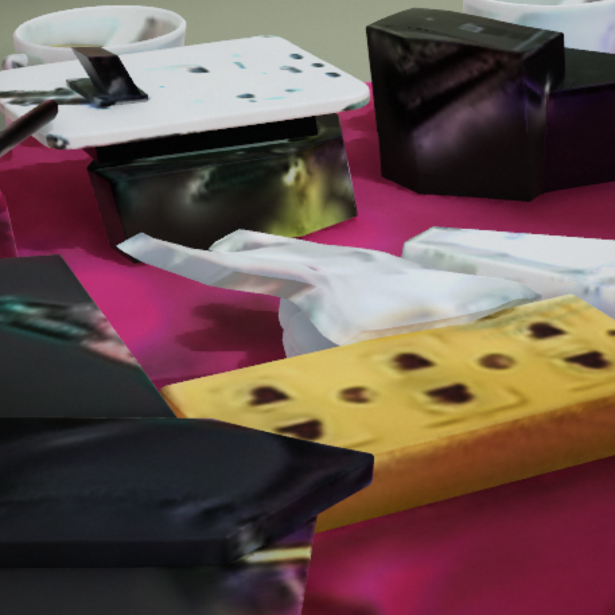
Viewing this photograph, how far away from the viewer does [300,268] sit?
0.365 meters

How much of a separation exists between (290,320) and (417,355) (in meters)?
0.045

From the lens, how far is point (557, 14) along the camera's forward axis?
0.573m

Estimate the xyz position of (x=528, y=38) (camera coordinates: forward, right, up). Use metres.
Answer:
(0.495, 0.087, 0.107)

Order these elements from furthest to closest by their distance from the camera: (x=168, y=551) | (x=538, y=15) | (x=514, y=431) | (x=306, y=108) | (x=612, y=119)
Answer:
(x=538, y=15)
(x=612, y=119)
(x=306, y=108)
(x=514, y=431)
(x=168, y=551)

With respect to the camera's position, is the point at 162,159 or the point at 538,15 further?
the point at 538,15

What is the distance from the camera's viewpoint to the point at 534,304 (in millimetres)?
377

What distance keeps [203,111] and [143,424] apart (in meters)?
0.197

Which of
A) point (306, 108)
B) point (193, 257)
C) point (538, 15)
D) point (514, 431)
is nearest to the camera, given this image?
point (514, 431)

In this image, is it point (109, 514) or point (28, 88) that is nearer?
point (109, 514)

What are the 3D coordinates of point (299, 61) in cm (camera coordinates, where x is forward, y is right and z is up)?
(51.5, -0.3, 10.1)

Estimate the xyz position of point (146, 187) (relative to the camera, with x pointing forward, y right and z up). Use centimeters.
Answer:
(46.6, -6.0, 4.4)

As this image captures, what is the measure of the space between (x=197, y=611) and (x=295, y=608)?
0.77 inches

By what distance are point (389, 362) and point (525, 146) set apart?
175 millimetres

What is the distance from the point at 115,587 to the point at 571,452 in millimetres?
138

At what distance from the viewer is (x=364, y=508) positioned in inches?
12.79

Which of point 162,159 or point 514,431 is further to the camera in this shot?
point 162,159

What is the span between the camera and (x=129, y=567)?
26.4 centimetres

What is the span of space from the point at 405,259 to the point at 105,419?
143mm

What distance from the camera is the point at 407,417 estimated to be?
1.073 feet

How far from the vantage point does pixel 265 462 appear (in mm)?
280

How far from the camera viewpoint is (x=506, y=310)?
0.375 m

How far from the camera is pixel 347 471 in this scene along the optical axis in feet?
0.904
